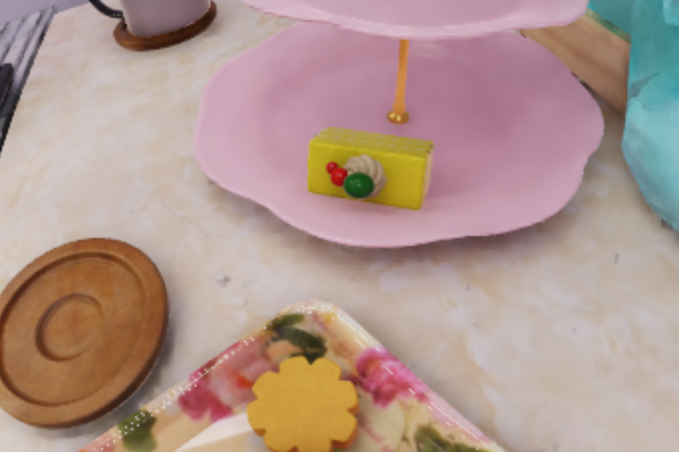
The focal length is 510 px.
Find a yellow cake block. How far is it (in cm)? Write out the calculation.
Position in the image: (336, 171)
Edge pixels: (308, 159), (430, 176)
Span in the image = sqrt((430 - 308)^2 + (176 - 159)^2) = 123 px
Real span: about 6.4 cm
Depth = focal length * real span / span in the image = 510 * 6.4 / 123 = 26.5 cm
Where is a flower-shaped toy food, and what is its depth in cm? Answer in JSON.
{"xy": [324, 419], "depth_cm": 18.4}
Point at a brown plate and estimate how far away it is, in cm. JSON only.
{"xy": [88, 294], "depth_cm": 22.8}
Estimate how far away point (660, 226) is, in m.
0.27
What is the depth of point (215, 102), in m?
0.32
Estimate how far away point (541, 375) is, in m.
0.21
